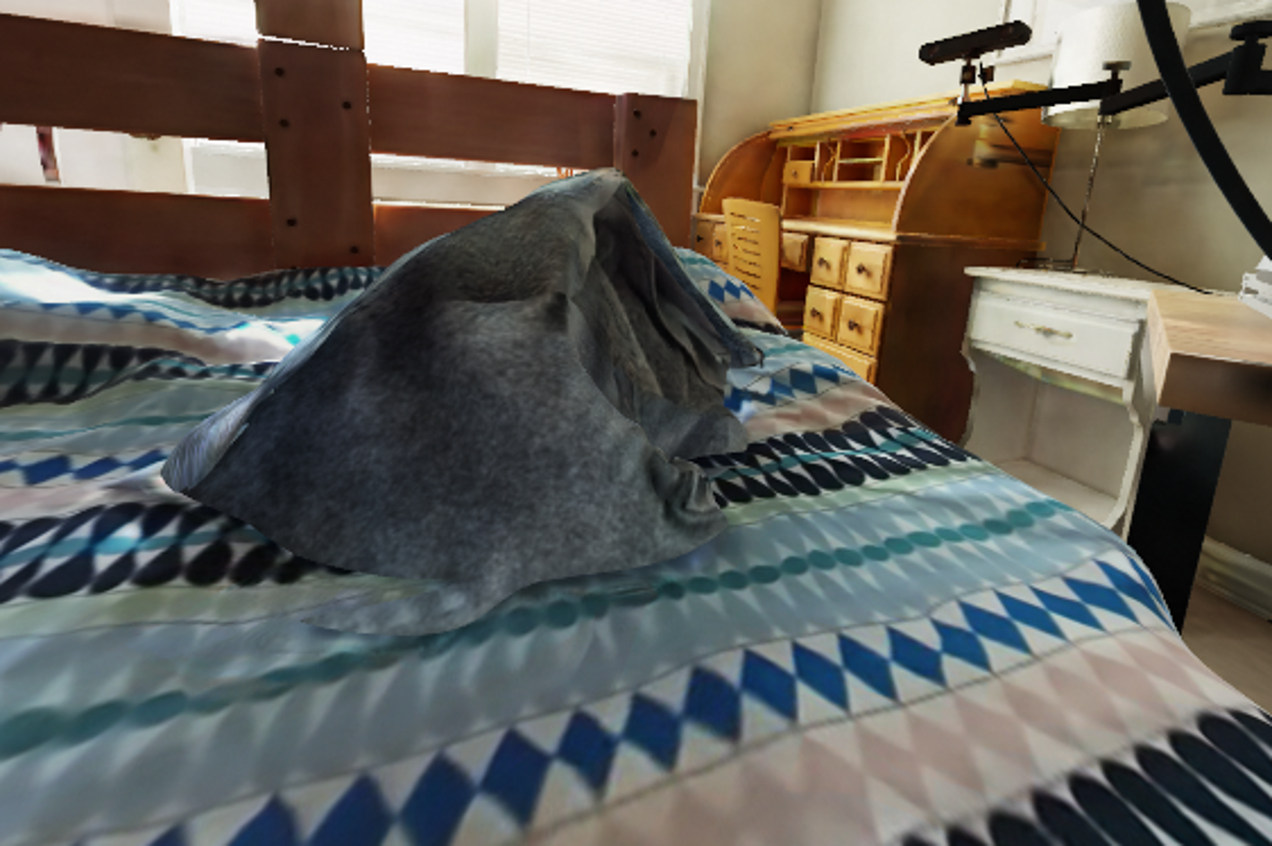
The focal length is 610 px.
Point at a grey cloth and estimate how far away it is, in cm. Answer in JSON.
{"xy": [557, 326], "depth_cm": 33.7}
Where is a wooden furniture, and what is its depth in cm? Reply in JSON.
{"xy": [935, 114], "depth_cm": 185.8}
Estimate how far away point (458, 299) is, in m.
0.351
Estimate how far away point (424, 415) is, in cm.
32.9
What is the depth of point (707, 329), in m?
0.510
